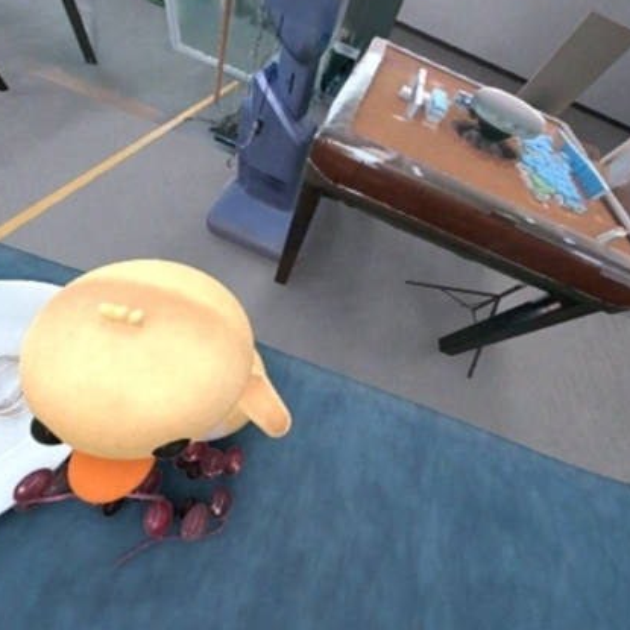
Query: which is deeper pixel (308, 551) or the yellow plush toy at (126, 359)
Result: pixel (308, 551)
Query: Is pixel (304, 410) farther from the camera than pixel (274, 403)?
Result: yes
Query: What depth would a depth sensor at the camera report for pixel (315, 500), in metres?
Result: 0.241 meters
Query: Could you work out the distance between the yellow plush toy at (126, 359) and pixel (308, 551), in metres?
Result: 0.251 meters
Query: Range to pixel (164, 357), in metres?
Result: 0.070 meters
Query: please estimate depth for pixel (172, 576)
In metres, please.
Result: 0.191 meters
Query: How much distance separates the camera from pixel (451, 541), in metres?
Result: 0.268 meters
